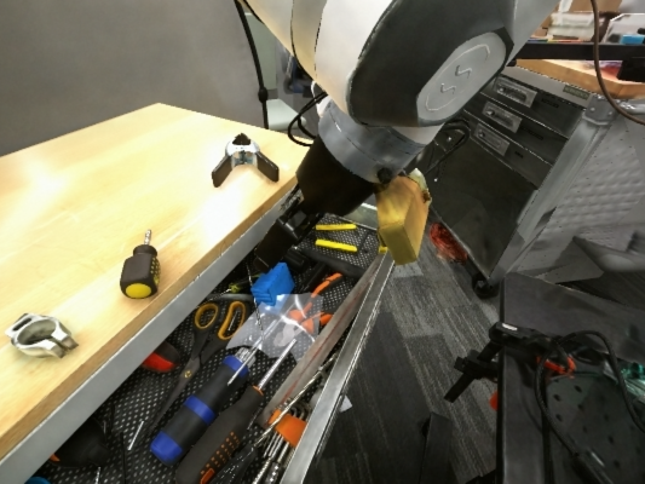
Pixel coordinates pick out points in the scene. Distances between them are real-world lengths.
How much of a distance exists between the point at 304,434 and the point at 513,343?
315 millimetres

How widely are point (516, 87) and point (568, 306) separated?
2.946 ft

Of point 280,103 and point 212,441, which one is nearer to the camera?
point 212,441

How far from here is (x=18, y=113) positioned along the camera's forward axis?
586 millimetres

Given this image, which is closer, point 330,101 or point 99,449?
point 330,101

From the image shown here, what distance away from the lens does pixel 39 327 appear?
0.848ft

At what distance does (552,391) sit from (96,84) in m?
0.991

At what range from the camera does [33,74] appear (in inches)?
22.68

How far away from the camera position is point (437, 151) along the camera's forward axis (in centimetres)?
163.3

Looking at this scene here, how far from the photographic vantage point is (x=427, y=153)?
1729mm

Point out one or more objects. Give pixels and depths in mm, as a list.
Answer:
- black orange screwdriver (236, 425): 302 mm
- drawer (320, 401): 301 mm
- blue block (282, 277): 436 mm
- metal ruler (327, 340): 398 mm
- silver ring clamp (45, 349): 238 mm
- clear plastic bag (292, 316): 408 mm

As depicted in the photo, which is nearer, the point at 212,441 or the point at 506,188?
the point at 212,441

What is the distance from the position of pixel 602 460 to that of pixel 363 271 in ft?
1.096

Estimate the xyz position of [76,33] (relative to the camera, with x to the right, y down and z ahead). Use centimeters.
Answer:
(-49.7, -42.1, 59.4)

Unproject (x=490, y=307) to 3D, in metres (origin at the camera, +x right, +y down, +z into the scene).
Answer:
(0.765, 0.302, 1.417)

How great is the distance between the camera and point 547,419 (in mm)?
358

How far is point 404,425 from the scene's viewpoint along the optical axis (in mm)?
1028

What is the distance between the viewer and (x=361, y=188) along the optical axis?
0.890 feet
